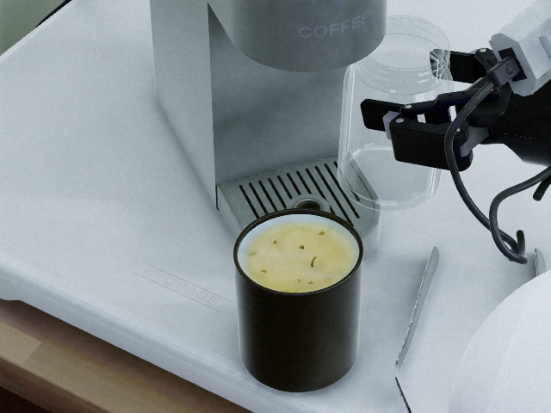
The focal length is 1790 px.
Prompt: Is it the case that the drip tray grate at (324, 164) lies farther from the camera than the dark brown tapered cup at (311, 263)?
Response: Yes

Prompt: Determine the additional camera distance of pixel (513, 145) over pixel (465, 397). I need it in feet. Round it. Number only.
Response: 2

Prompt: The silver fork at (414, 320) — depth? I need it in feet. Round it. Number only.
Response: 4

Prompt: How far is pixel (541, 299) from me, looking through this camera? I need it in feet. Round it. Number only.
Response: 2

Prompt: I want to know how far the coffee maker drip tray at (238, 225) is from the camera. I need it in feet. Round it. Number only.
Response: 4

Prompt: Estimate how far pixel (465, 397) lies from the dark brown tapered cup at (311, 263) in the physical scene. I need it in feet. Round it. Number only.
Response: 2

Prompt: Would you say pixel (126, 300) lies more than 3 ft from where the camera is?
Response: Yes

